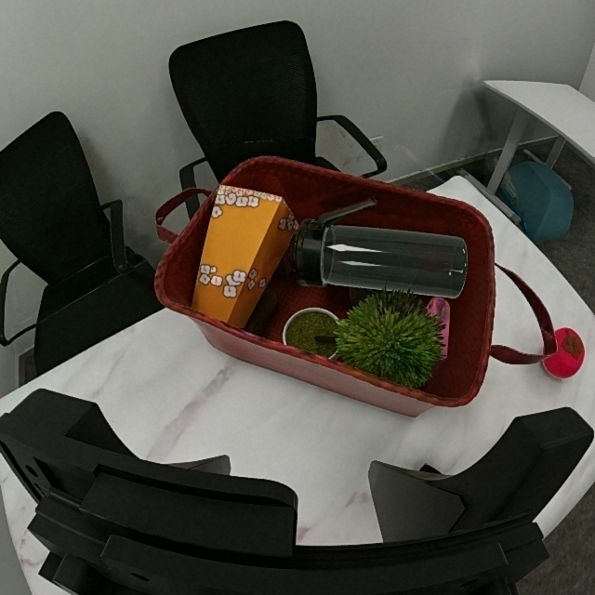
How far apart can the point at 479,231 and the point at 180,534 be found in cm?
42.5

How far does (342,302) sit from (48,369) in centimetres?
100.3

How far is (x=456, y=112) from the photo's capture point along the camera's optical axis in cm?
135.6

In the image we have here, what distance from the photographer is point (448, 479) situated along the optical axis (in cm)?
6.7

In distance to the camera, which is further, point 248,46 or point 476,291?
point 248,46

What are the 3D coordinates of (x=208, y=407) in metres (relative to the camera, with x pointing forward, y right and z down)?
(0.410, -0.129, 0.160)

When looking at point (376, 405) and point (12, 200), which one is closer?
point (376, 405)

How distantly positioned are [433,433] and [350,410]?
12.5cm

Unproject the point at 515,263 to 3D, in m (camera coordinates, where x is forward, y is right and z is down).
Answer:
(0.486, 0.426, -0.066)

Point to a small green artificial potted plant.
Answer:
[384,350]

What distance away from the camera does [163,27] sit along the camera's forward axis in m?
0.59

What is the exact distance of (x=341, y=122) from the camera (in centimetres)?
90.2

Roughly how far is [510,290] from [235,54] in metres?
0.98

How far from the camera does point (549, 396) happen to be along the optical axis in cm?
35.5

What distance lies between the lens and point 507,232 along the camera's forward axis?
525 mm

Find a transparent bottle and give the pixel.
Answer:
[417, 270]

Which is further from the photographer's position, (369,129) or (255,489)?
(369,129)

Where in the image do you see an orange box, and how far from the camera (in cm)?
(231, 290), 37.2 cm

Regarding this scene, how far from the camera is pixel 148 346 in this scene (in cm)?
46.8

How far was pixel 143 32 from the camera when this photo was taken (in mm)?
569
